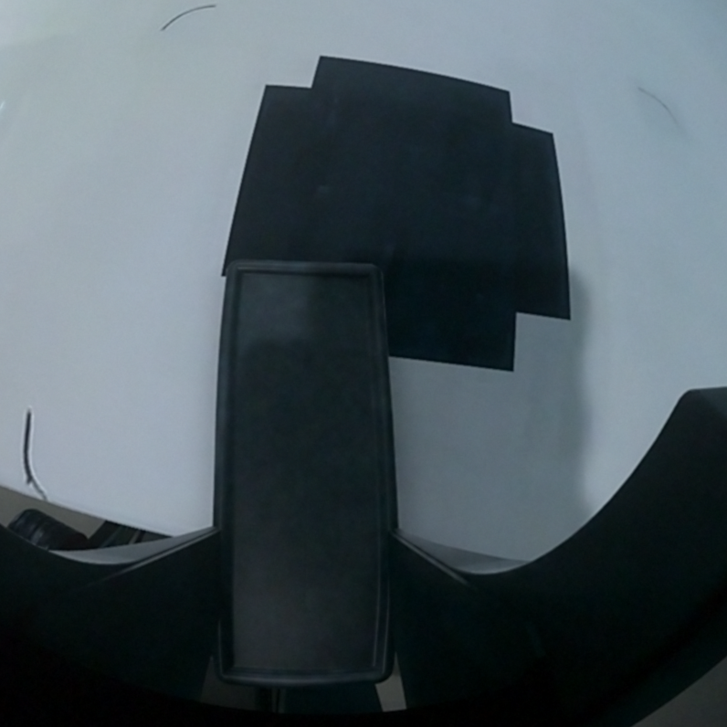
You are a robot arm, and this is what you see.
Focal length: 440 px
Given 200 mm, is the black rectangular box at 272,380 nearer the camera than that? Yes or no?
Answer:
yes
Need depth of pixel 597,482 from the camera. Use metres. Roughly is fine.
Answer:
0.16 m
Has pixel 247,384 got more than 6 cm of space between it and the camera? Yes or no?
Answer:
yes
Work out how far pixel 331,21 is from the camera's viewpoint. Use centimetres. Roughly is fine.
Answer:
19 cm
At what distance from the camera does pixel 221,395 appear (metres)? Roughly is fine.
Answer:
0.12 m
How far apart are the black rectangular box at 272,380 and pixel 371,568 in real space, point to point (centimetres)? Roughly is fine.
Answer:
6 cm
